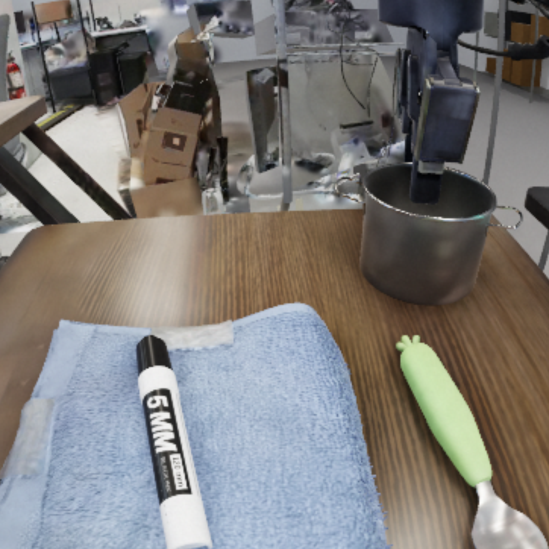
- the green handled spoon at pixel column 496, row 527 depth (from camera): 178 mm
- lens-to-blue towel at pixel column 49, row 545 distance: 148 mm
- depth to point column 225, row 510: 166 mm
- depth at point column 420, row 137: 282 mm
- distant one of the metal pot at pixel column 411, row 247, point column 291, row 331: the metal pot at pixel column 411, row 247
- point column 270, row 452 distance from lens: 190 mm
